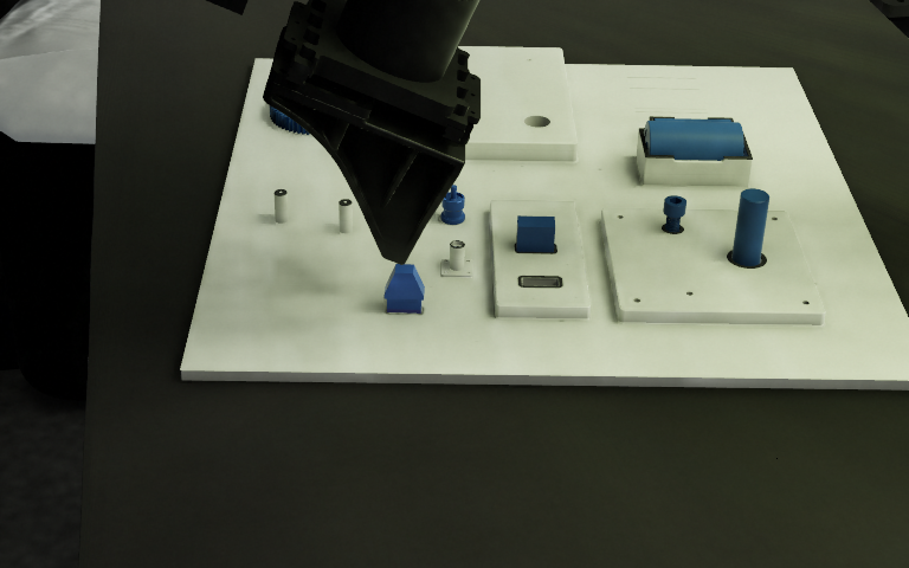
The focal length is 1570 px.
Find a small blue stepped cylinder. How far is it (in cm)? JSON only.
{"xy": [456, 201], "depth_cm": 91.2}
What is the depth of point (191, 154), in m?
1.002
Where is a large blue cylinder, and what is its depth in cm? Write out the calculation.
Pixel: (729, 136)
Edges: (694, 122), (694, 160)
Size in pixels = 160 - 122 = 38 px
Actual size ≈ 2.5 cm
Depth = focal length · actual size / size in pixels = 1570 · 2.5 / 38 = 103.3 cm
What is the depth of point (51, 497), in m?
2.015
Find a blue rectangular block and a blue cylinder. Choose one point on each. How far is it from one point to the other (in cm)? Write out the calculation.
Blue rectangular block: pixel (528, 233), depth ≈ 87.2 cm
Blue cylinder: pixel (752, 202), depth ≈ 85.0 cm
Gap across the image ≈ 12.1 cm
Depth gap = 87.2 - 85.0 = 2.2 cm
Total distance = √(gap across the image² + depth gap²) = √(12.1² + 2.2²) = 12.3 cm
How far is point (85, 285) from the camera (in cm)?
204.1
